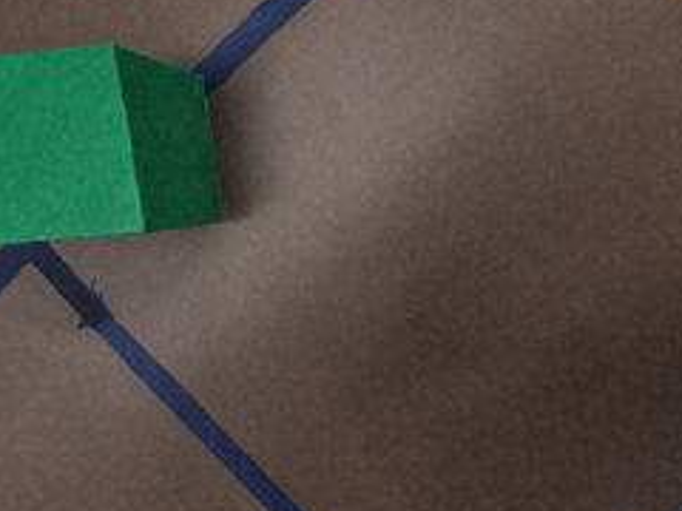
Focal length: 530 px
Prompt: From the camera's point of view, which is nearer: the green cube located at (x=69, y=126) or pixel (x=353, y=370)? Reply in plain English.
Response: The closer one is the green cube located at (x=69, y=126).

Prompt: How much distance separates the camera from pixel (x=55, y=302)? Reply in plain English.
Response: It's roughly 22 centimetres from the lens.

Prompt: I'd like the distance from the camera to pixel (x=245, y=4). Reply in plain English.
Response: It's about 19 centimetres away.

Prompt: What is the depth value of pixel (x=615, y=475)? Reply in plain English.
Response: The depth is 19 centimetres.

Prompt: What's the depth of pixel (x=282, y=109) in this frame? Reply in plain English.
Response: Looks like 19 centimetres.

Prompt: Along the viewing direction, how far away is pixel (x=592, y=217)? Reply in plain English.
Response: The camera is 18 centimetres from pixel (x=592, y=217).

